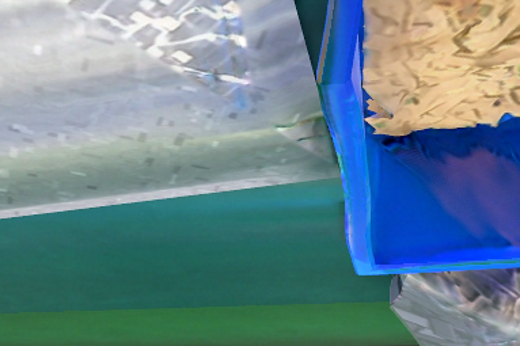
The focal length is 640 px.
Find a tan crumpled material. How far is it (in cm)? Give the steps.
Pixel: (447, 40)
Endpoints: (429, 54), (511, 38)
Size in the image = √((511 - 429)² + (54 - 38)²) = 84 px
Real size ≈ 2.9 cm
Depth = focal length × real size / size in the image = 640 × 2.9 / 84 = 22.1 cm
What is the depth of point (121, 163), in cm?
30.4
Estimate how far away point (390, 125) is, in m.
0.277
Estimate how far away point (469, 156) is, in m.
0.275
